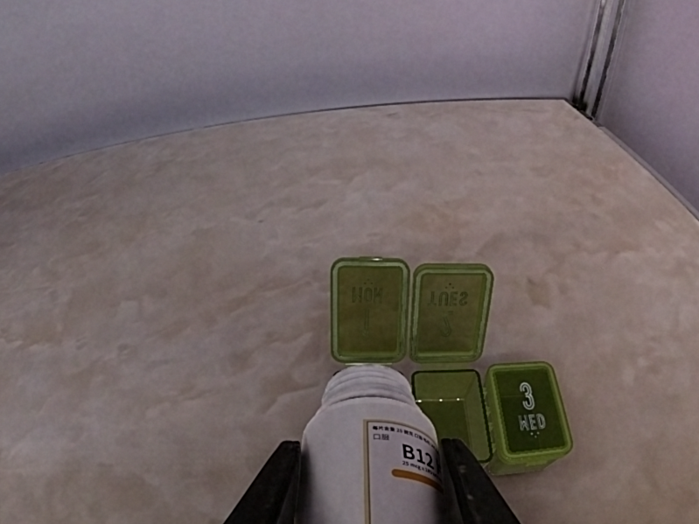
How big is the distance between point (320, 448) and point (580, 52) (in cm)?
51.0

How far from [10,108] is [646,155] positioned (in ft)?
2.205

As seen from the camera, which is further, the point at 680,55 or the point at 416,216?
the point at 680,55

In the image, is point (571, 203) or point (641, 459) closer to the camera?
point (641, 459)

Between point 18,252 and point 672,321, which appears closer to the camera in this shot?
point 672,321

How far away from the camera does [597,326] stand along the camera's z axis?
0.652ft

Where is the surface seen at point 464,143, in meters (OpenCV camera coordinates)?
(0.090, -0.093, 0.328)

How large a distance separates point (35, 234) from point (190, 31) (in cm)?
21.6

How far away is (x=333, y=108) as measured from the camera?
16.35 inches

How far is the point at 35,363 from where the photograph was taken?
186 millimetres

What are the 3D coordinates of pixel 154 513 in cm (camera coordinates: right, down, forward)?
(-7.7, 9.8, 14.0)

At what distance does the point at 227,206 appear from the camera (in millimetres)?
274

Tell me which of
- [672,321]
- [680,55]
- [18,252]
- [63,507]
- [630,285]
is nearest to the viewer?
[63,507]

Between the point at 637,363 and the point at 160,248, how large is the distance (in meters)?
0.271

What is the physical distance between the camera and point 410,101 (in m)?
0.430

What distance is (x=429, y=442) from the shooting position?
0.092m

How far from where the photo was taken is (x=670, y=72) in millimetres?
328

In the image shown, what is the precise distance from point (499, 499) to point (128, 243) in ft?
0.829

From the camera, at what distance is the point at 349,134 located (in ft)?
1.111

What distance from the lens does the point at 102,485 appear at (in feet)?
0.478

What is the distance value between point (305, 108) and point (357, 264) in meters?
0.304

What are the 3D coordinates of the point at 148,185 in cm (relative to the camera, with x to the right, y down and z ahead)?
(-14.8, -5.5, 29.6)

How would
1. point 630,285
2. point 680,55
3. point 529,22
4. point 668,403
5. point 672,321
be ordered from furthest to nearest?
point 529,22, point 680,55, point 630,285, point 672,321, point 668,403
